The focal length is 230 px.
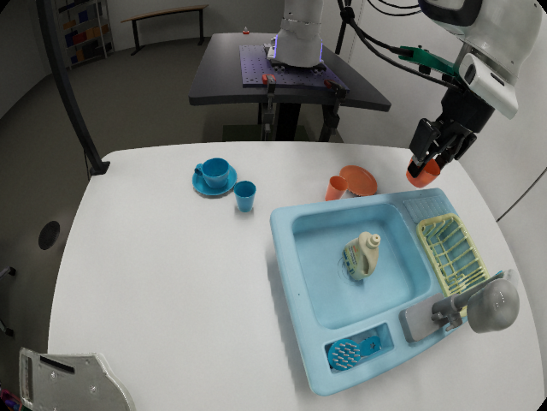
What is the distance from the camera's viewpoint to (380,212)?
38.9 cm

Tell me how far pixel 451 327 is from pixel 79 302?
1.940 ft

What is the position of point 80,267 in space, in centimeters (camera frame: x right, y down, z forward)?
(-38.0, 12.2, 33.0)

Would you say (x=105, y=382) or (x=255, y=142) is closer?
(x=105, y=382)

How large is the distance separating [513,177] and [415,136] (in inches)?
22.78

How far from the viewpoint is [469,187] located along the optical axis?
23.33 inches

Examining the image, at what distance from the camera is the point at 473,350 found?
0.285 meters

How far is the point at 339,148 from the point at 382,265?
35.8 centimetres

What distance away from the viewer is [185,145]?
1.822 ft

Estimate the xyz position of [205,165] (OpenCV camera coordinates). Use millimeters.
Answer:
(-142, -83, 462)

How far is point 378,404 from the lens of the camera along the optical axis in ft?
0.805

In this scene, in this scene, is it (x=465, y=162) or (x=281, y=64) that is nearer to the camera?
(x=281, y=64)

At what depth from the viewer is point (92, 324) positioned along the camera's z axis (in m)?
0.274

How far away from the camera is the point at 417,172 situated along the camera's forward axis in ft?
1.028

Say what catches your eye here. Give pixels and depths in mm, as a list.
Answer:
- blue brush (339, 351): 220 mm
- yellow green dish rack (429, 254): 303 mm
- orange cup (422, 180): 322 mm
- detergent bottle (361, 266): 311 mm
- grey toy faucet (495, 306): 77 mm

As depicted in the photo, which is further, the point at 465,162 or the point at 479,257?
the point at 465,162

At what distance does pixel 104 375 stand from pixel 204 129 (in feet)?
5.564

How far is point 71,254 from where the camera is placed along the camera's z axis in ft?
1.115
